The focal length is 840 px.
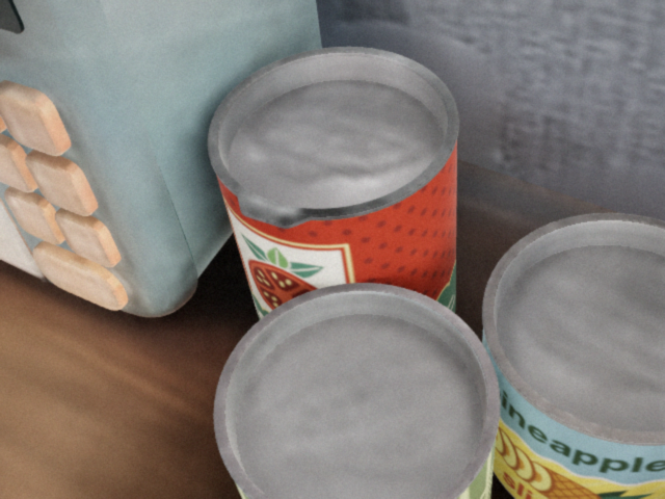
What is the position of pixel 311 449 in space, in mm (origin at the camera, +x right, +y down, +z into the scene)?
(-5, 45, 189)

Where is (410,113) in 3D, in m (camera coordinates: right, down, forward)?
(0.021, -0.036, 0.222)

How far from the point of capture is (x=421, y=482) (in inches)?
7.15

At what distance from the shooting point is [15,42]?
18.4 cm

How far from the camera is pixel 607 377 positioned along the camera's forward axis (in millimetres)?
192

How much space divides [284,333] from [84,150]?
66mm

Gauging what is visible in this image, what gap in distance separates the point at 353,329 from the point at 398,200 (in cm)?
3.8

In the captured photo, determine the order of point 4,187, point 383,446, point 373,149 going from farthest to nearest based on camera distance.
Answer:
1. point 4,187
2. point 373,149
3. point 383,446

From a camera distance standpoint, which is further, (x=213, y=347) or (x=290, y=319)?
(x=213, y=347)

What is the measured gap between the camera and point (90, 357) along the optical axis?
0.872 feet

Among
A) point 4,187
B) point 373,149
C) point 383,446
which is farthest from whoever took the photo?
point 4,187

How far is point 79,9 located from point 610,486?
15.5cm

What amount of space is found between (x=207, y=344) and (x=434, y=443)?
100 mm

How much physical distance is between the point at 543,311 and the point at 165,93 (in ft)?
0.350

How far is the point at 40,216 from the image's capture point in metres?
0.237

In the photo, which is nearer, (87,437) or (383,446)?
(383,446)

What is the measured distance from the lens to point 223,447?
0.597 ft

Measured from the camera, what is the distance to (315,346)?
0.207 m

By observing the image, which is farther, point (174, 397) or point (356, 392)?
point (174, 397)

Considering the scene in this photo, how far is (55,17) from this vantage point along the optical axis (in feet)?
0.559

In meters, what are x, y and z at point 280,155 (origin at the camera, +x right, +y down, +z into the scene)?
(-0.014, -0.024, 0.217)

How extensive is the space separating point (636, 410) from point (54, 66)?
148 millimetres

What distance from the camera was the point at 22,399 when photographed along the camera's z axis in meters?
0.258
